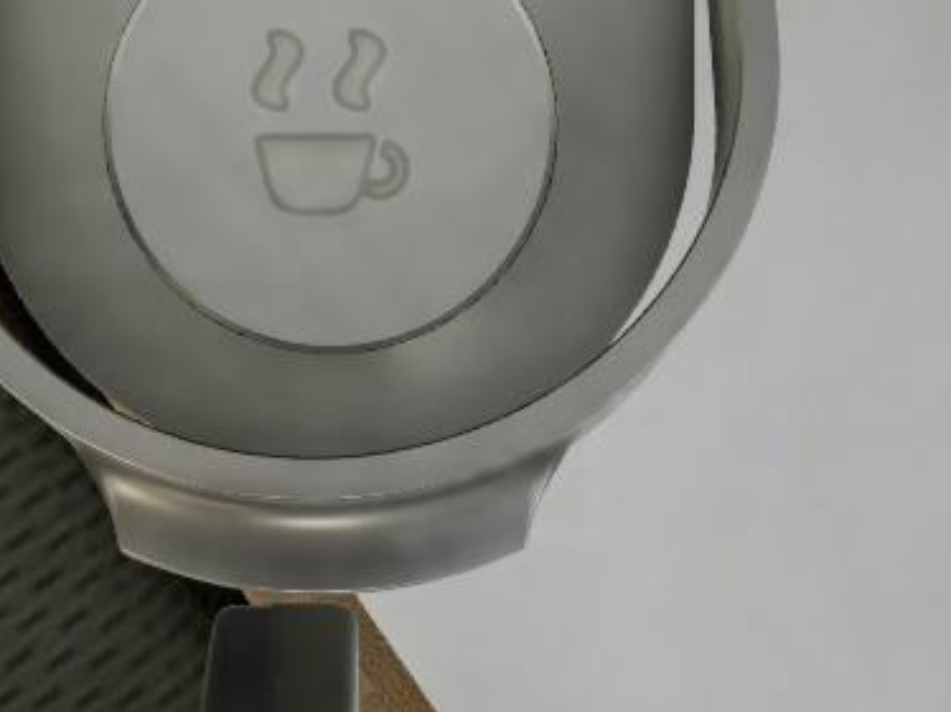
To bring the tool in line with point (642, 136), nudge it right.
In the wrist camera image, the vertical offset of point (642, 136) from the gripper's pointing line is 3 centimeters up.
Projected onto the approach axis, the distance from the fingertips to point (642, 136) comes to 9 centimeters.
